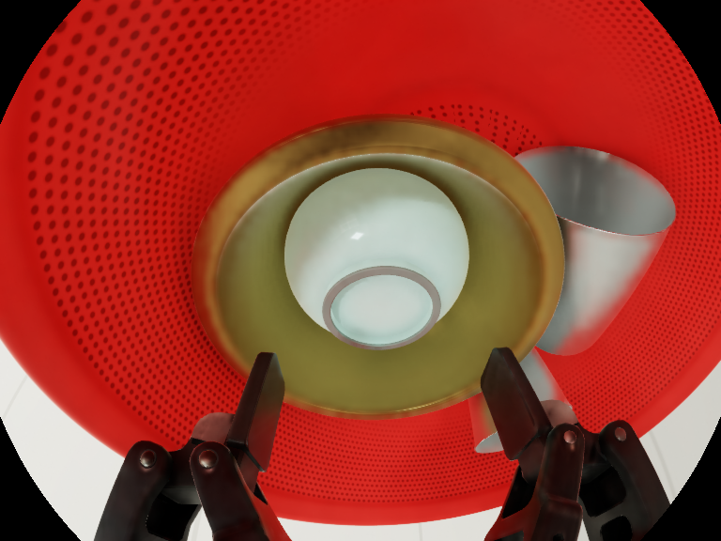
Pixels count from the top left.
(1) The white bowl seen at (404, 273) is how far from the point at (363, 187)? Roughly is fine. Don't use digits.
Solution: five centimetres
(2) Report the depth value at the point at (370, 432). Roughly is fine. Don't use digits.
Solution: twenty-two centimetres
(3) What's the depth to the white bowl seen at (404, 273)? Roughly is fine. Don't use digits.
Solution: twelve centimetres
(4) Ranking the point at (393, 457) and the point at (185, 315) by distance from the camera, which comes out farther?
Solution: the point at (393, 457)
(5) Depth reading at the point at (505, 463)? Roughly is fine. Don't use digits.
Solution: nineteen centimetres
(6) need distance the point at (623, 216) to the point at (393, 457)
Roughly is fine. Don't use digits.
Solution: twenty-eight centimetres
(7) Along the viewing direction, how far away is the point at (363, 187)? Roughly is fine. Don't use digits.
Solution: thirteen centimetres
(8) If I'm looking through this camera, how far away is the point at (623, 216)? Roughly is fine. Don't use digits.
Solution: thirteen centimetres
